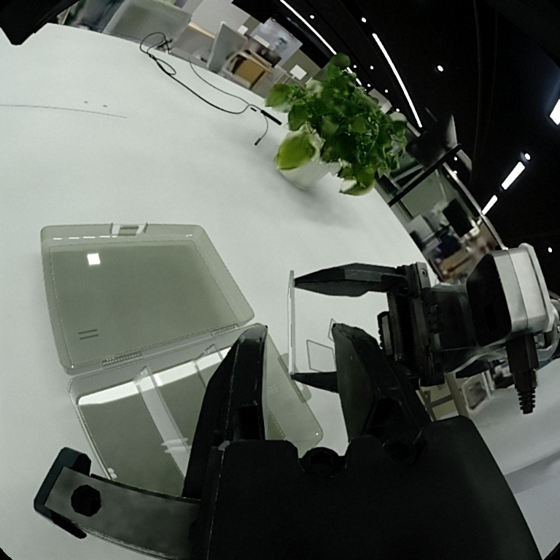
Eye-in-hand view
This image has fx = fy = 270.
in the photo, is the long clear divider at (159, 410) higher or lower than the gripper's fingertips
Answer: Lower.
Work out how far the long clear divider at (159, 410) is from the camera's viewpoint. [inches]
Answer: ~5.7 inches.
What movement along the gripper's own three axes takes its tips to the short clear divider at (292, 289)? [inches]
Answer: Left 0.1 inches; up 0.2 inches; forward 1.0 inches.
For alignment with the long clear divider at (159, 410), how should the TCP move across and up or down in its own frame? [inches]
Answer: Left 3.4 inches; down 2.9 inches.
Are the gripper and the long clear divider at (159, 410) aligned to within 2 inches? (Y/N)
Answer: N.
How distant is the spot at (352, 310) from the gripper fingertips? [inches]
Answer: ~14.3 inches.
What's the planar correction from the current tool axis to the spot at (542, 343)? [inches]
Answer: Right 9.0 inches; down 2.0 inches.
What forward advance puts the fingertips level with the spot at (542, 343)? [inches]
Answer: ~1.0 inches.
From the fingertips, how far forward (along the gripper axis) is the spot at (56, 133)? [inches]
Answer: ~7.0 inches.
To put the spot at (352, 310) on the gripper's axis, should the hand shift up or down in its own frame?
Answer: Down.
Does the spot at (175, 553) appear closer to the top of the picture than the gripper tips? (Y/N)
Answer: N.
